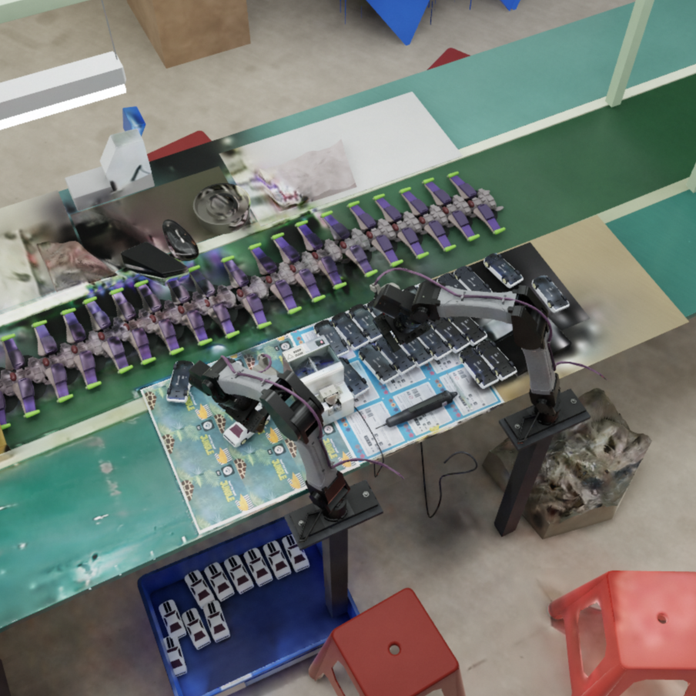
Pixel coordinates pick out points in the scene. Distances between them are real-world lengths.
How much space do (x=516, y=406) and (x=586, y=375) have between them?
1.001 feet

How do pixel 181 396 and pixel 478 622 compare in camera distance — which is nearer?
pixel 181 396

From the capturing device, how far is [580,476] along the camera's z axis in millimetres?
2903

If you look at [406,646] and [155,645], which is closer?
[406,646]

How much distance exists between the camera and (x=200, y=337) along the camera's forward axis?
247.3cm

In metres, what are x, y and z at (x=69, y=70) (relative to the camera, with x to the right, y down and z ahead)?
(-0.409, -0.408, 1.317)

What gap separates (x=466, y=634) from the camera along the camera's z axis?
9.028 ft

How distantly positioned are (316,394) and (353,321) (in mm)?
290

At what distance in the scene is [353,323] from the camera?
2.486 meters

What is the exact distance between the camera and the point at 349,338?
245.8cm

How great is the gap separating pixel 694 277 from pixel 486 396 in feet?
2.551

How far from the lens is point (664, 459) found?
10.159 feet

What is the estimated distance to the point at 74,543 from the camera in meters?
2.155

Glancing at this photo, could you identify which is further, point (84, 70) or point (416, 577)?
point (416, 577)

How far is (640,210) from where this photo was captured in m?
2.781

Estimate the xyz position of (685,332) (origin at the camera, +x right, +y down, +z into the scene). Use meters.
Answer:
(1.300, -0.061, 3.406)

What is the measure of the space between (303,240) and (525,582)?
129.7 cm
